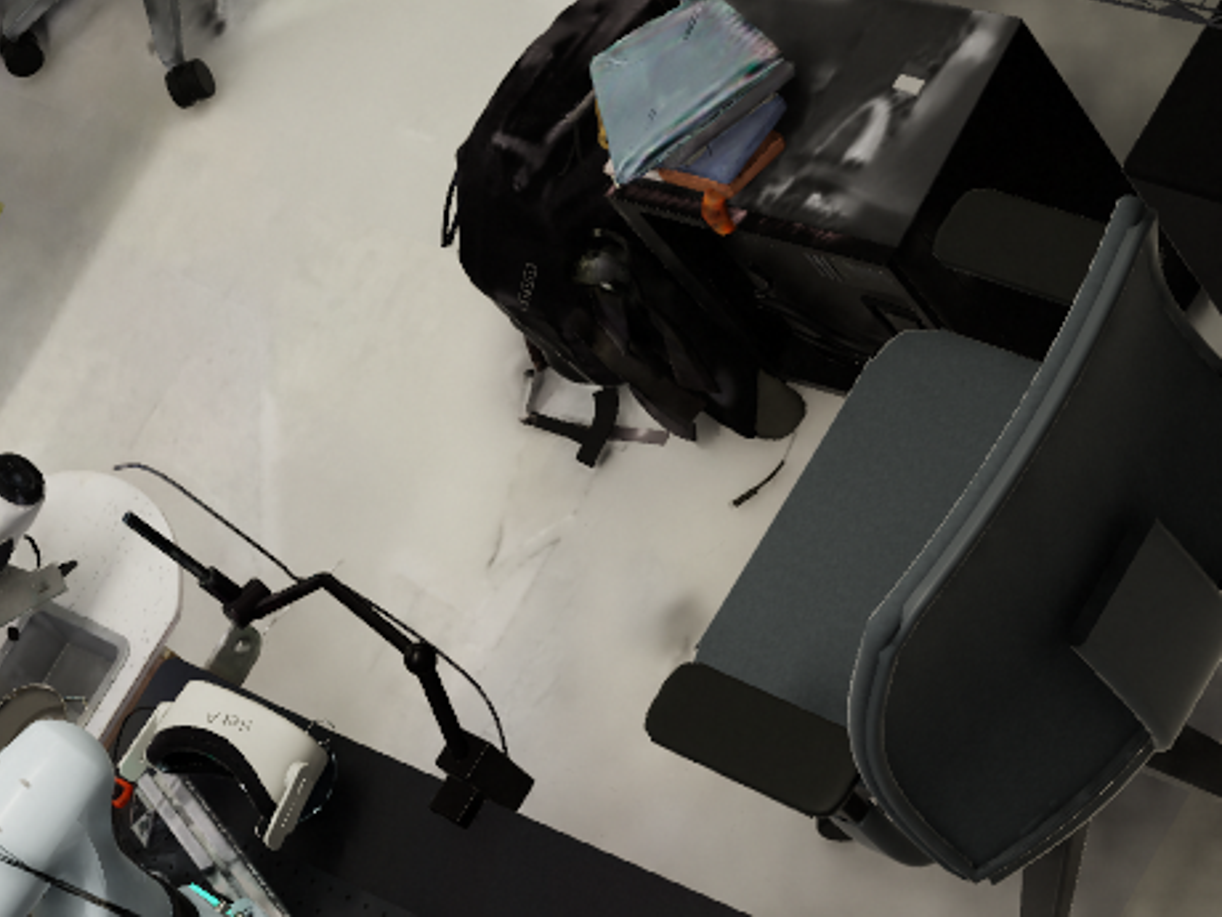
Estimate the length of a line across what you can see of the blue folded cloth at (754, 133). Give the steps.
Actual size ≈ 12.5 cm
Edge pixels: (700, 177), (785, 109)
Size in the image = √((785 - 700)² + (177 - 109)²) = 109 px
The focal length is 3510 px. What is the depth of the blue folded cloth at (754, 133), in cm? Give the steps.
Depth = focal length · actual size / size in the image = 3510 · 12.5 / 109 = 402.5 cm
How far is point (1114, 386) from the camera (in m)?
3.205
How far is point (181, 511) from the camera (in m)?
4.889
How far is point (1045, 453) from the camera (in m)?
3.050
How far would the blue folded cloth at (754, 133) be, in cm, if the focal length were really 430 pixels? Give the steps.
Depth = focal length · actual size / size in the image = 430 · 12.5 / 109 = 49.3 cm
